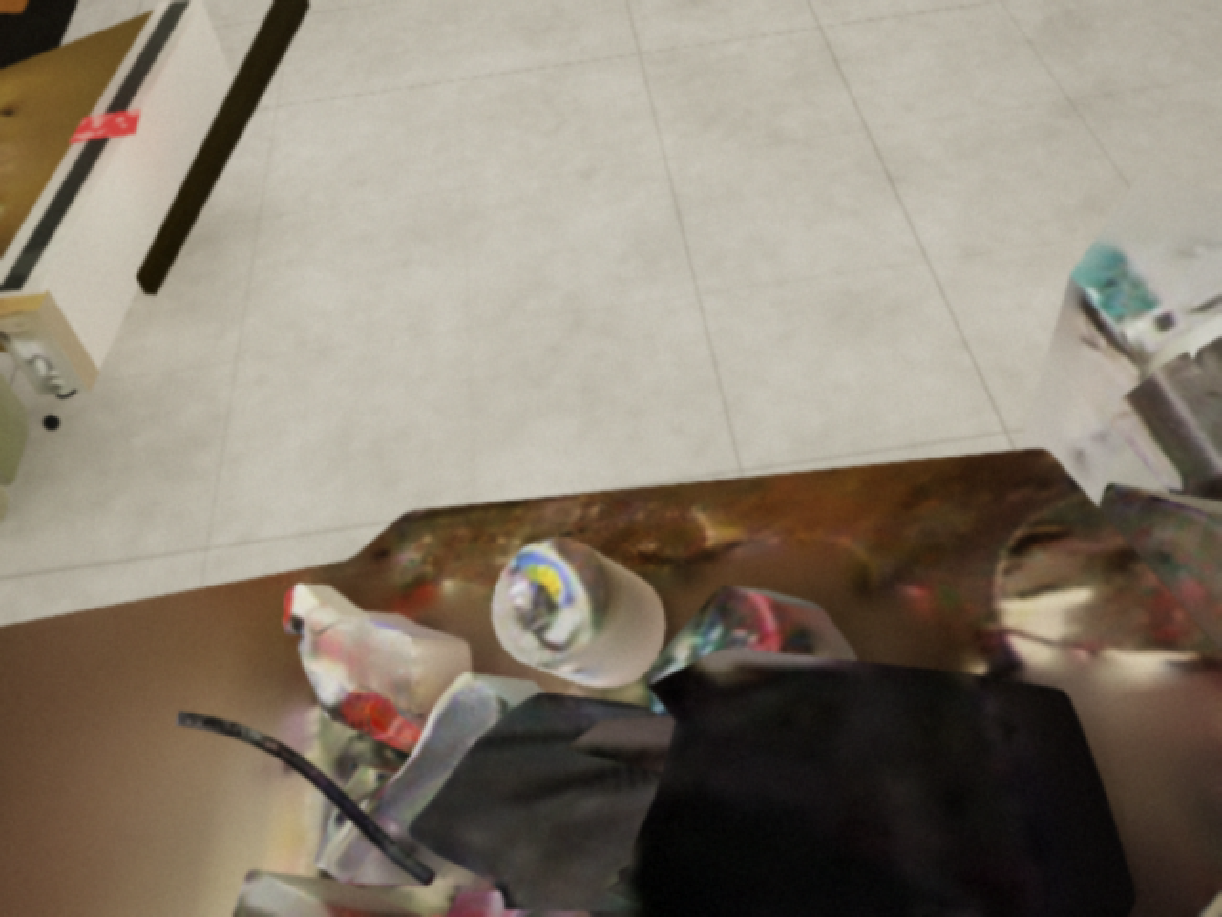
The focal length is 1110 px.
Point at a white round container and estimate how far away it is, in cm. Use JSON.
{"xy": [592, 640], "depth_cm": 51.1}
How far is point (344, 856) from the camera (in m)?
0.47
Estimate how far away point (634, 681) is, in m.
0.56
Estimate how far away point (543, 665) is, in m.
0.51
